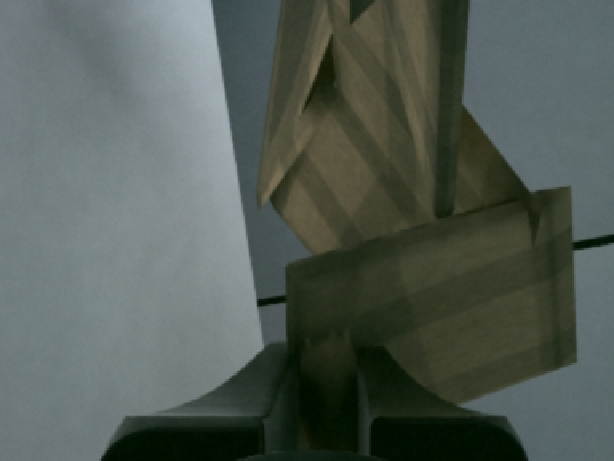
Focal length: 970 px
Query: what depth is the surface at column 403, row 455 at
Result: Its depth is about 148 millimeters.
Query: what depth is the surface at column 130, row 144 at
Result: Its depth is about 458 millimeters.
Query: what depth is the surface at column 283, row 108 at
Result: Its depth is about 324 millimeters.
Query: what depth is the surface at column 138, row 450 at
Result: Its depth is about 146 millimeters.
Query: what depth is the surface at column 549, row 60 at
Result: Its depth is about 569 millimeters.
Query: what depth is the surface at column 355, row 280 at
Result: Its depth is about 190 millimeters.
